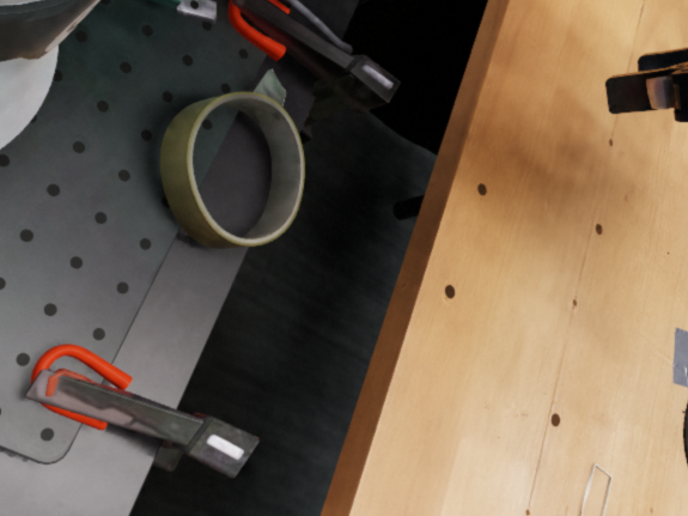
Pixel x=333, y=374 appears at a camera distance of 148.0 cm.
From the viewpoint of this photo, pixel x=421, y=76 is 144.7 cm away.
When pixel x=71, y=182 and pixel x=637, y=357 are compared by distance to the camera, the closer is pixel x=71, y=182.
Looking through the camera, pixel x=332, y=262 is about 151.1 cm away.
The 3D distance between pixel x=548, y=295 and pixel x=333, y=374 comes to 95.5 cm.
